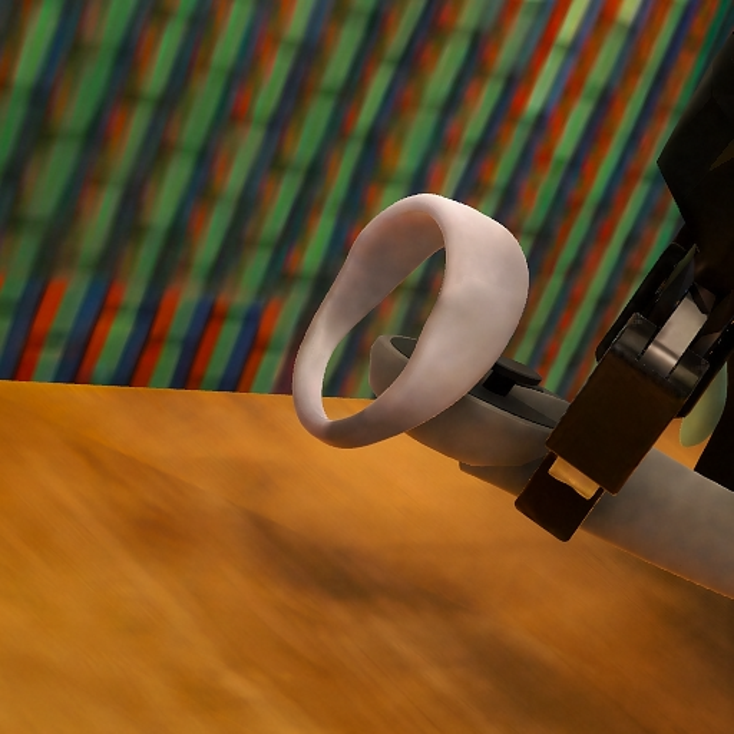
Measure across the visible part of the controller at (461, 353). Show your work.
Actual size ≈ 8.9 cm
Edge pixels: (327, 294), (567, 400)
Size in the image = √((567 - 327)² + (400 - 294)²) = 262 px
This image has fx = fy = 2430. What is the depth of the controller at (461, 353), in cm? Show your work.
Depth = focal length × actual size / size in the image = 2430 × 8.9 / 262 = 82.5 cm
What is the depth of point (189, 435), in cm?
87.7
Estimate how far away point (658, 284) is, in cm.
73.6
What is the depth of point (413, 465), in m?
0.939
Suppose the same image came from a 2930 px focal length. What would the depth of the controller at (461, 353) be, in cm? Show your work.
Depth = focal length × actual size / size in the image = 2930 × 8.9 / 262 = 99.5 cm
